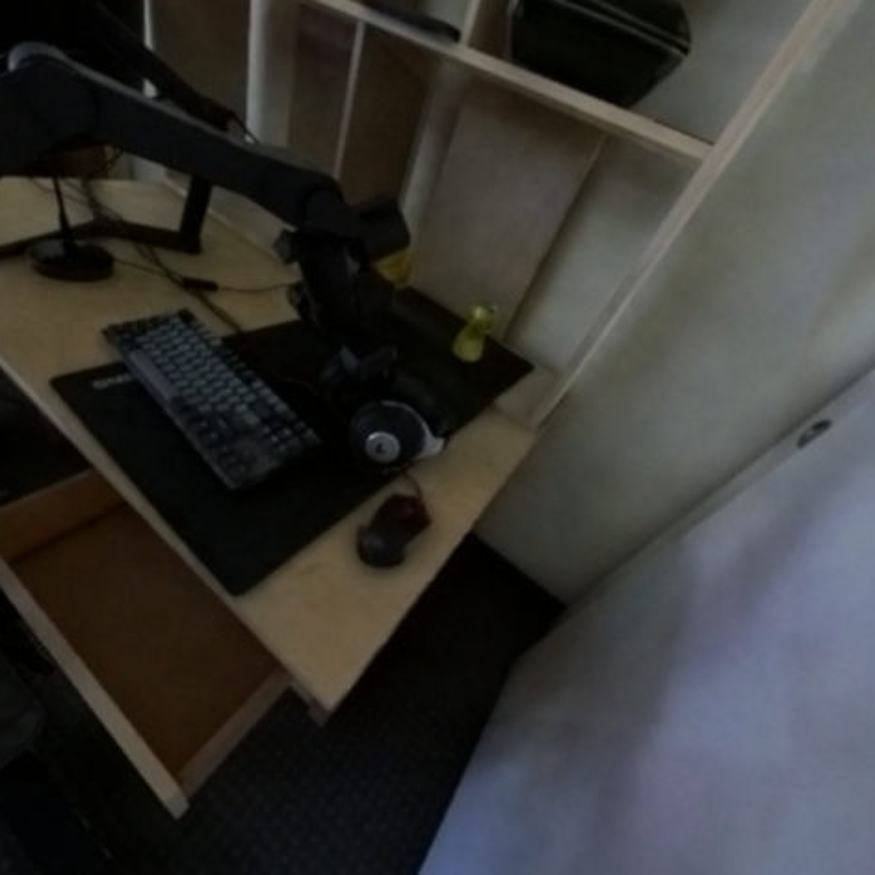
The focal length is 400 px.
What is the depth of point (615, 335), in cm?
90.1
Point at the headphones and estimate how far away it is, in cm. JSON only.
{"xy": [405, 430], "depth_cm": 53.9}
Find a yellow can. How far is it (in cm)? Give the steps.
Position in the image: (489, 318)
Opposite edges: (462, 360), (490, 302)
Apparent size = sqrt((490 - 462)^2 + (360 - 302)^2) = 64 px
Real size: about 13.1 cm
Distance = focal length * real size / apparent size = 400 * 13.1 / 64 = 81.9 cm
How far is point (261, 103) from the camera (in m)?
1.158
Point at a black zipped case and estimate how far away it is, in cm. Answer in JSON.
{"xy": [626, 28], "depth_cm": 50.8}
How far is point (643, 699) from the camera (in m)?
0.559
